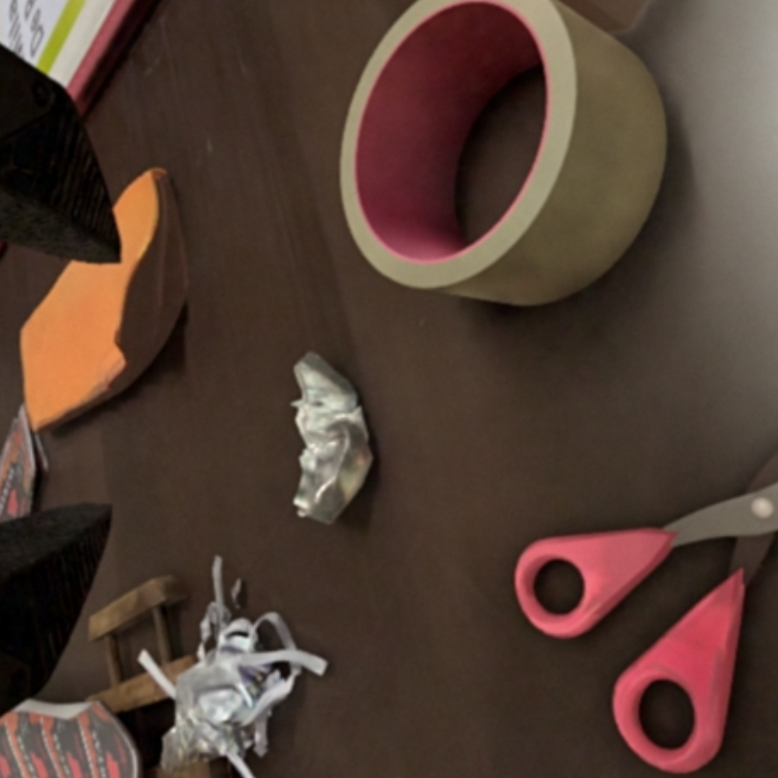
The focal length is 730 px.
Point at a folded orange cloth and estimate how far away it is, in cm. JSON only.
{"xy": [89, 337], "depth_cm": 49.9}
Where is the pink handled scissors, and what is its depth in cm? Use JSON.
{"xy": [697, 646], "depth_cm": 19.9}
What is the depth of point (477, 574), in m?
0.265
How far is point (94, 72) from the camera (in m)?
0.518
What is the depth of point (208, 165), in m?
0.420
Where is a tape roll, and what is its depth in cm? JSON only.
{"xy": [542, 237], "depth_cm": 20.1}
